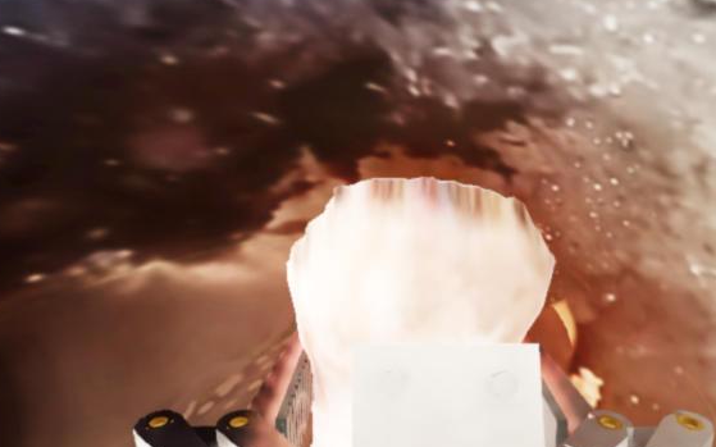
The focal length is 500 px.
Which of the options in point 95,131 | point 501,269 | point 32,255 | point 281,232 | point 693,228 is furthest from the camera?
point 281,232

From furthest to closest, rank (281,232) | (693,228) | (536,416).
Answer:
(281,232) → (693,228) → (536,416)

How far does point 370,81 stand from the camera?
196mm

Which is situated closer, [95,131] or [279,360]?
[279,360]

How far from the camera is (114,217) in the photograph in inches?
9.55

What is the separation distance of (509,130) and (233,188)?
136 millimetres

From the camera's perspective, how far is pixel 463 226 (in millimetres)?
150

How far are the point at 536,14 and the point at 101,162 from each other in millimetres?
181

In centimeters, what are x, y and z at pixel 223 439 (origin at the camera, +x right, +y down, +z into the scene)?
(-3.1, 5.0, 11.8)

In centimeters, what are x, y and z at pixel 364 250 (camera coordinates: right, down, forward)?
(0.2, 0.8, 15.0)

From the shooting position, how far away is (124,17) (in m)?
0.166

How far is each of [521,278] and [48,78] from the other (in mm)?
173

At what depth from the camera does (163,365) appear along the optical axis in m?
0.290

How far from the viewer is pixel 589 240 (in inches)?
8.76

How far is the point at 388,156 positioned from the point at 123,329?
168mm

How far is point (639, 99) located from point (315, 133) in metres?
0.132

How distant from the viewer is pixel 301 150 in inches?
9.40

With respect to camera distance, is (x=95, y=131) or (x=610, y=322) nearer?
(x=95, y=131)

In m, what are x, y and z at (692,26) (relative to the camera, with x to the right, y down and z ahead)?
(0.083, -0.049, 0.120)

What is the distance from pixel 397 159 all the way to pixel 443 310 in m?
0.105

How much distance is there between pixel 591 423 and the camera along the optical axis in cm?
11.7

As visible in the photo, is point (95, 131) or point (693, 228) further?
point (95, 131)

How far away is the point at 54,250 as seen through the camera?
0.239 meters
